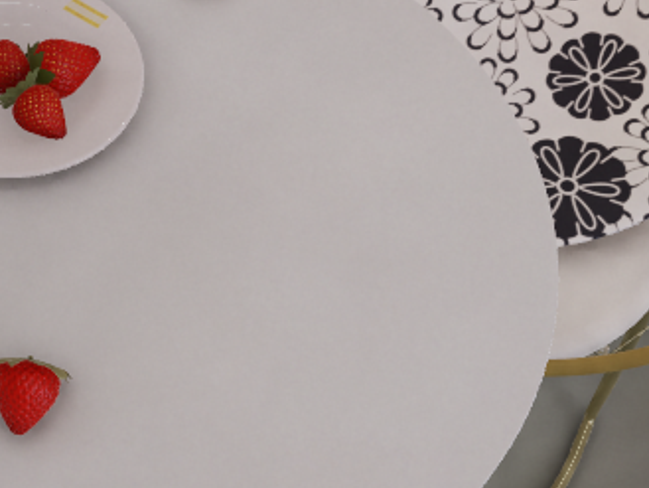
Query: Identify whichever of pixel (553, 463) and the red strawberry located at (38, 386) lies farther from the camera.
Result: Pixel (553, 463)
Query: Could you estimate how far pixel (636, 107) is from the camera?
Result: 41.0 in
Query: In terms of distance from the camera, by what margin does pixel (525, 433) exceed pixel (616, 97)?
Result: 16.9 in
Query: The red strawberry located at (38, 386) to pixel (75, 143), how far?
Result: 6.5 in
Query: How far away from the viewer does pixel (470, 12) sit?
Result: 42.6 in
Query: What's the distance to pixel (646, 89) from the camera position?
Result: 41.1 in
